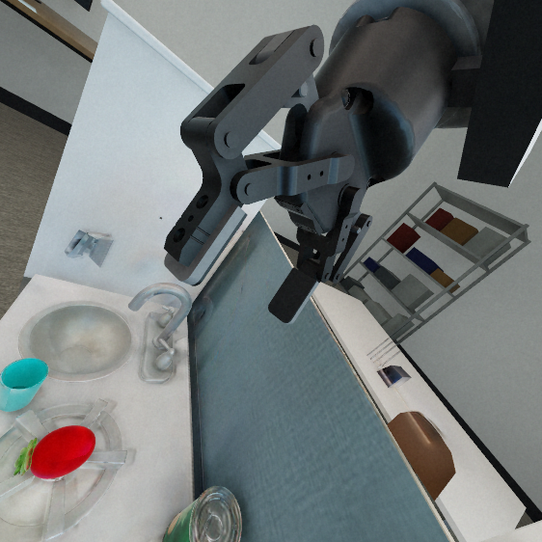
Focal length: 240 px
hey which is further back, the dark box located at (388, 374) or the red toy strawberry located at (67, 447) The dark box lies farther out.
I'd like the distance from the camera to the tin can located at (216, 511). Approximately 0.286 meters.
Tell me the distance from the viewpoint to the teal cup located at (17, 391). Around 0.270 meters.
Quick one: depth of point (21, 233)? Point (21, 233) sits about 1.041 meters away.
